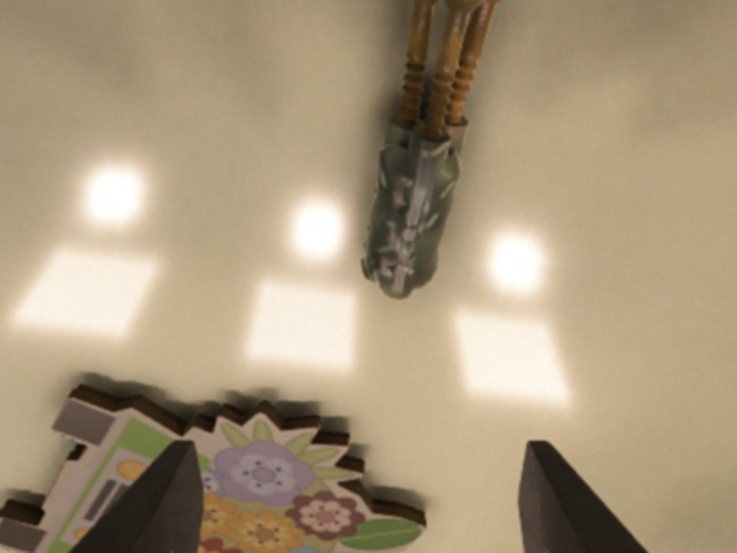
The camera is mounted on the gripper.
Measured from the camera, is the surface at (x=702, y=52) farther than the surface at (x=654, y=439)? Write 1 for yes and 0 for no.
0

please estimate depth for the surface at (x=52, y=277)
0.16 meters

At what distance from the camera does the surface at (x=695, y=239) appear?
0.15 meters

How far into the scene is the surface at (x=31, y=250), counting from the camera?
0.16 meters

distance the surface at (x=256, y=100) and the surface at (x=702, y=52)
0.09 meters

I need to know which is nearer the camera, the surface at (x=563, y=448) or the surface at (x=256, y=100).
The surface at (x=256, y=100)

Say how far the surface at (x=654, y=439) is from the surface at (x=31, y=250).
0.17 meters

